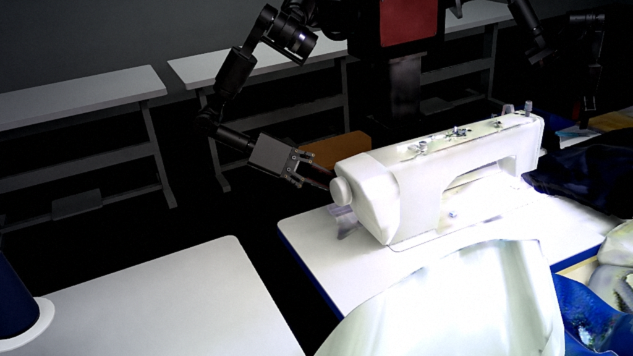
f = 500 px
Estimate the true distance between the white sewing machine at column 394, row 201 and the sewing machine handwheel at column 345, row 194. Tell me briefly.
They're about 11.8 centimetres apart.

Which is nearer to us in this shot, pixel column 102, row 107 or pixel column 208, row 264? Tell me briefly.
Pixel column 208, row 264 is closest.

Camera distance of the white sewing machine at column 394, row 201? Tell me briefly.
Somewhere near 117.3 centimetres.

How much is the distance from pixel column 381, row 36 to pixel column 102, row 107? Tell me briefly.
That's roughly 158.0 centimetres.

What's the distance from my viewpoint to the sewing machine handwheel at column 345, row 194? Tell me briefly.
Roughly 119.3 centimetres from the viewpoint.

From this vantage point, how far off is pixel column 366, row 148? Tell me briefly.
Around 249.6 centimetres.

